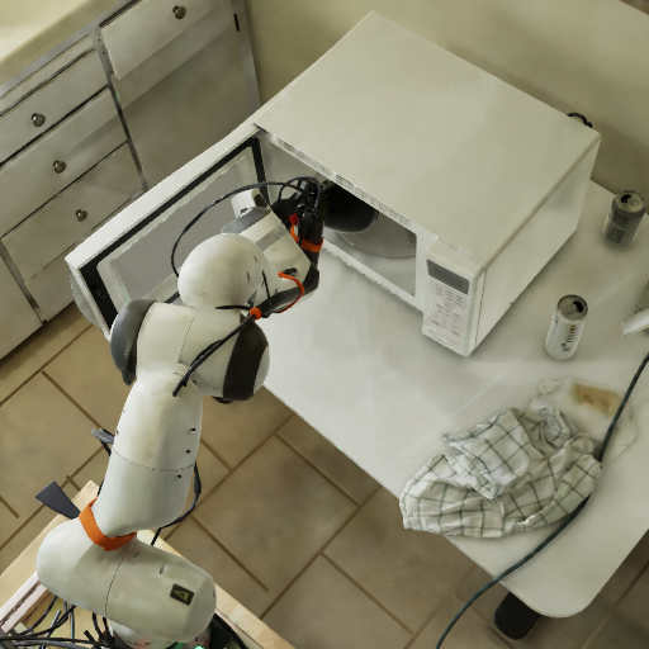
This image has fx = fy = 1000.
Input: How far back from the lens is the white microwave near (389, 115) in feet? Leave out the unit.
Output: 6.0
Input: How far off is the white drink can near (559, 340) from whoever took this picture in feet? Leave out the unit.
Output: 6.1
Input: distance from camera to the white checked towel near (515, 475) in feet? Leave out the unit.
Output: 5.8
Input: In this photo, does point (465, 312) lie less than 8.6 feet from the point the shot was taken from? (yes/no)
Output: yes
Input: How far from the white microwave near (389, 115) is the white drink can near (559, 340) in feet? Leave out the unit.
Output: 1.7
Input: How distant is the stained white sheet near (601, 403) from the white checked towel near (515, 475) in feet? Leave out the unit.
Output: 0.8
